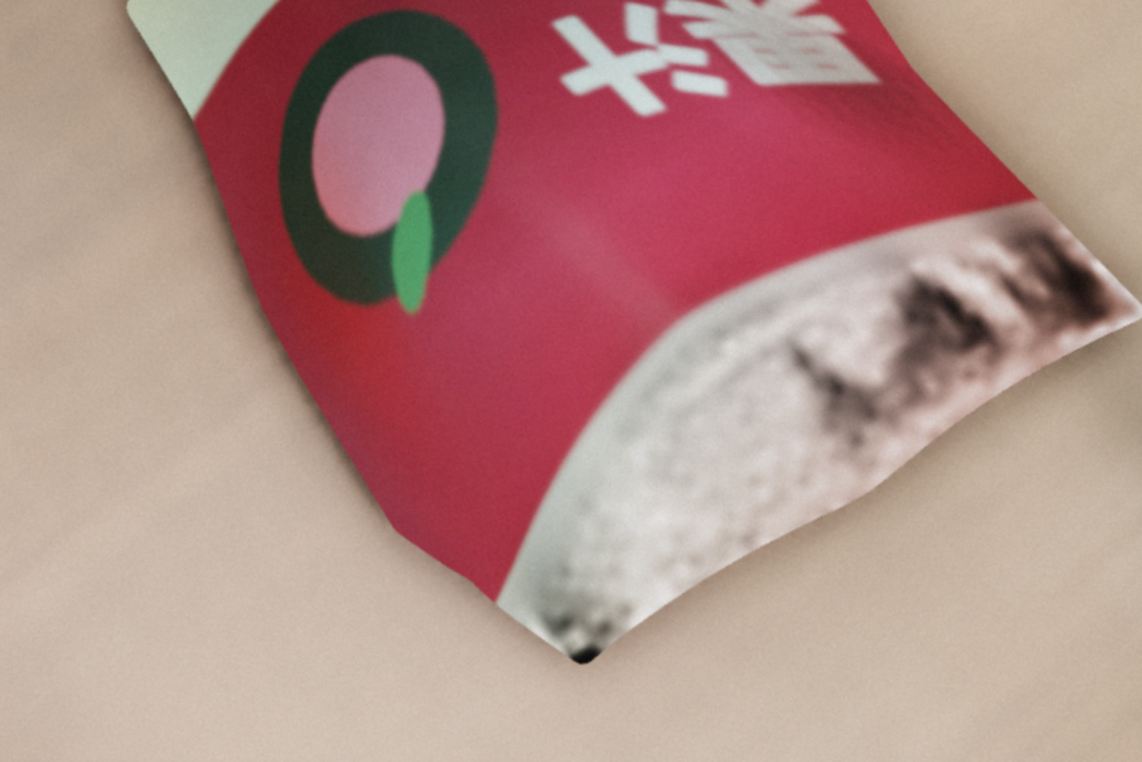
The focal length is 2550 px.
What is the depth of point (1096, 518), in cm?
33.0
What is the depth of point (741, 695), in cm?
32.0
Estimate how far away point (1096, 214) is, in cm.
33.9
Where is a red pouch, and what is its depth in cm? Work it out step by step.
Location: (606, 312)
Opposite edges: (296, 368), (869, 4)
Apparent size = √((869 - 296)² + (368 - 4)²) = 679 px
Physical size ≈ 8.7 cm
Distance = focal length · physical size / apparent size = 2550 · 8.7 / 679 = 32.7 cm
